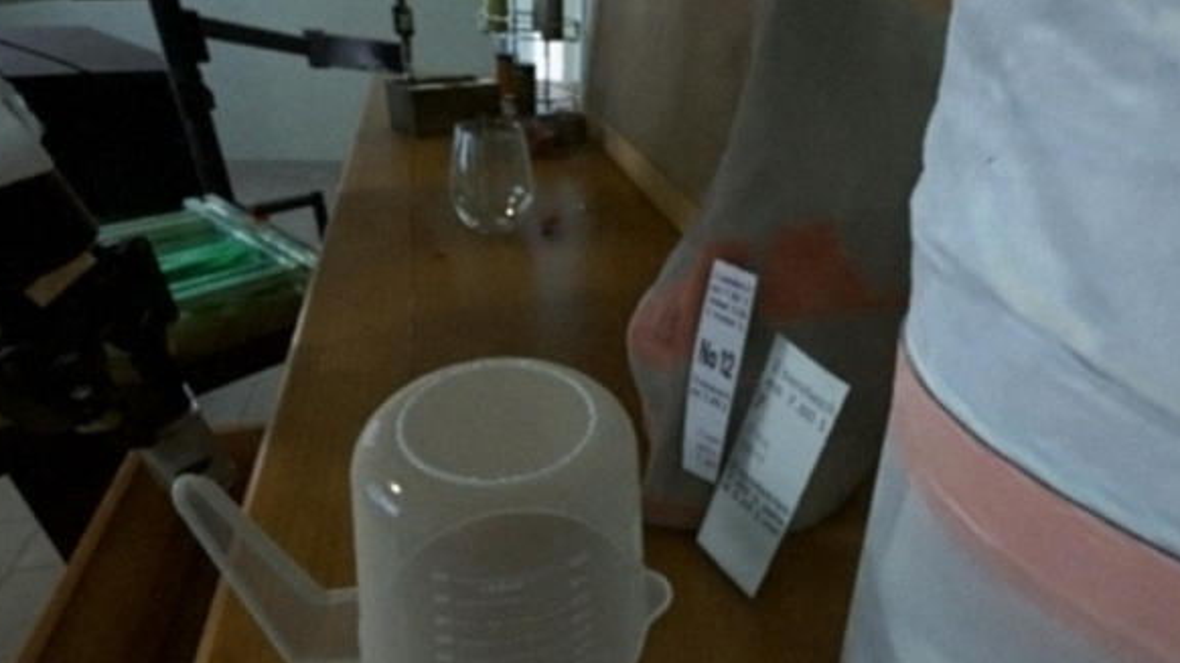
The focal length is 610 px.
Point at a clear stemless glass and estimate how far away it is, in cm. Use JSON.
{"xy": [501, 175], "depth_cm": 63.4}
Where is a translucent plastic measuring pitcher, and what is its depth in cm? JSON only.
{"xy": [481, 562], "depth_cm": 19.9}
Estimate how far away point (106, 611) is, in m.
0.429
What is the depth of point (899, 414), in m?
0.191
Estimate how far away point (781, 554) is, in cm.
34.7
